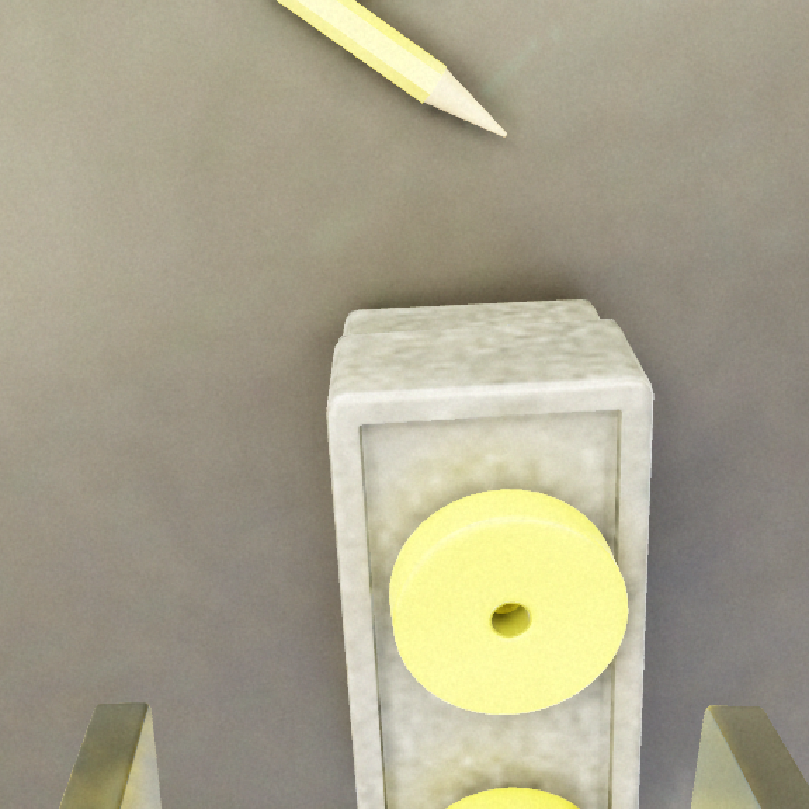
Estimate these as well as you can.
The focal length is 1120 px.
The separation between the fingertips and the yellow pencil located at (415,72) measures 4.5 inches.
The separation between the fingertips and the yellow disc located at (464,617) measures 1.0 inches.
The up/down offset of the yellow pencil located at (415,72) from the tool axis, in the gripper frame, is 3.0 inches up.
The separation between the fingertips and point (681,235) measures 4.5 inches.
